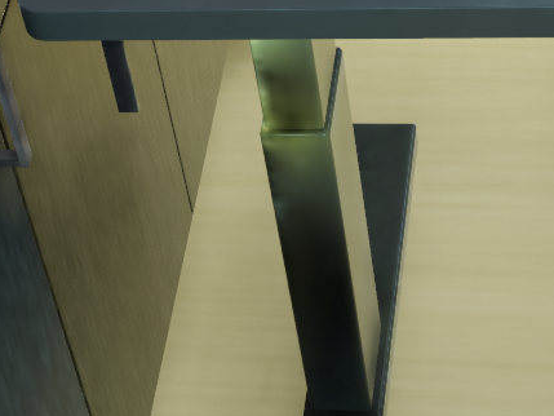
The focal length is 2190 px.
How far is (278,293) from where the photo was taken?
2208 mm

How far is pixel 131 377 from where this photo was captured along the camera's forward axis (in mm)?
1922

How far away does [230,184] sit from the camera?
7.605 feet

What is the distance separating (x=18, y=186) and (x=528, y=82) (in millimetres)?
907

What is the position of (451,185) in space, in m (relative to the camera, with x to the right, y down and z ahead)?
(0.180, -0.023, 2.278)

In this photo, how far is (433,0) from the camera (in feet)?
4.133

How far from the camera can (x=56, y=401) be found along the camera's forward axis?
5.544ft

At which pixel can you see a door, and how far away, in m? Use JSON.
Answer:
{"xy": [193, 109], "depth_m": 2.149}

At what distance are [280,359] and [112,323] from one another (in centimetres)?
33.0

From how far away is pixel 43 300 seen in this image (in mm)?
1651

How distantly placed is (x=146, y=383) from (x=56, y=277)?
1.039 feet

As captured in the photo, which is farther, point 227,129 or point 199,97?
point 227,129

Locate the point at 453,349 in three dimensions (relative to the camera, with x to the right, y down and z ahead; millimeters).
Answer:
(172, 137, 2133)

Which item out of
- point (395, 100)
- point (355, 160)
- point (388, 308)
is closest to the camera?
point (355, 160)

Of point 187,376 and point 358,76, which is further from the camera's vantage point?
point 358,76

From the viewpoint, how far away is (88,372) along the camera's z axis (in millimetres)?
1782

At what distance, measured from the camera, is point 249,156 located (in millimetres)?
2341

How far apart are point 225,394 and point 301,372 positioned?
0.077 metres
